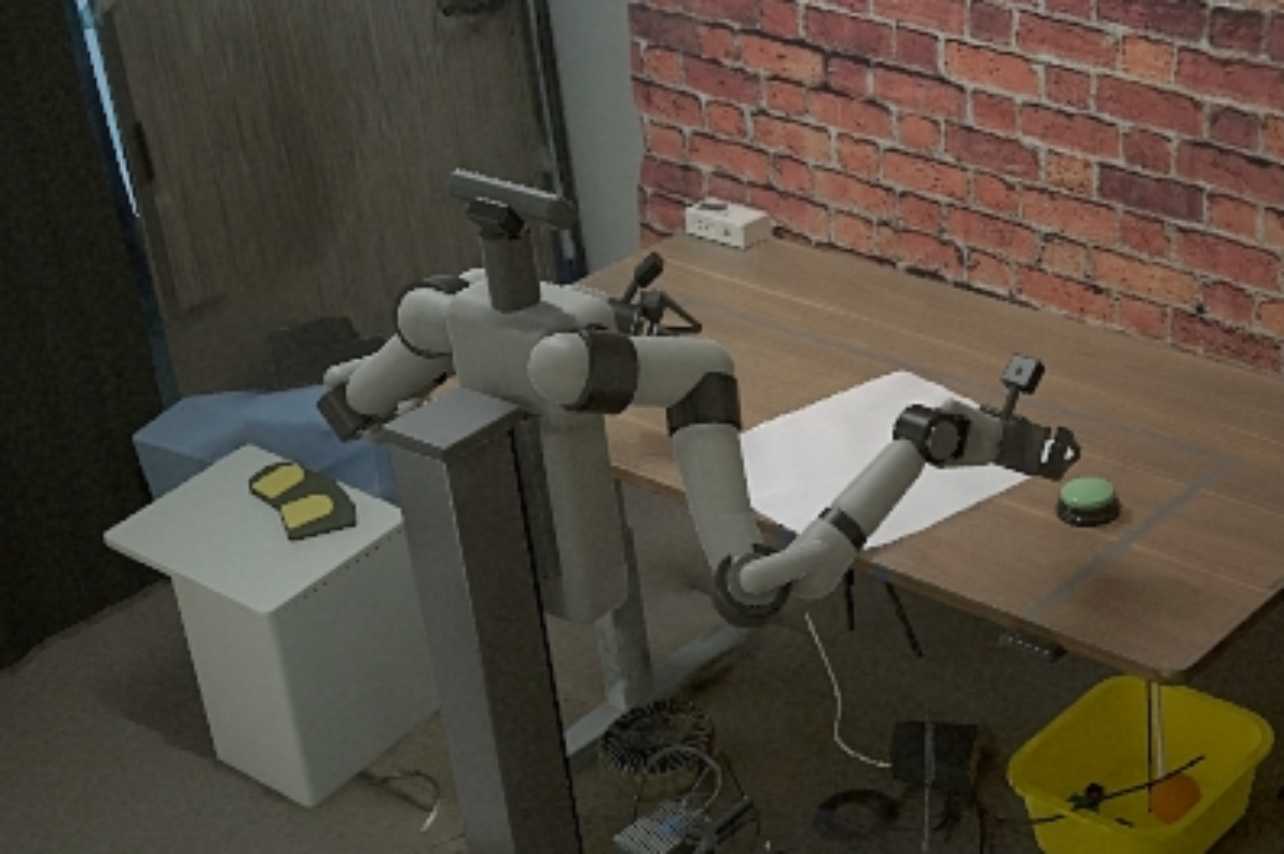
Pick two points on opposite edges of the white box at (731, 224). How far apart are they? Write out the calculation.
True size ≈ 15.6 cm
Edges: (686, 213), (772, 234)
Apparent size = √((772 − 686)² + (234 − 213)²) = 89 px
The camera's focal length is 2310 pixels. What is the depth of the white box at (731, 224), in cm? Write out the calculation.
Distance = focal length × true size ÷ apparent size = 2310 × 15.6 ÷ 89 = 404.9 cm
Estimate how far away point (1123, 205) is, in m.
3.49
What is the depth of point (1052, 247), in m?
3.62
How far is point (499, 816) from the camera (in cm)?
287.2
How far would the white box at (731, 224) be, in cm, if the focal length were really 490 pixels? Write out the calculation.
Distance = focal length × true size ÷ apparent size = 490 × 15.6 ÷ 89 = 85.9 cm
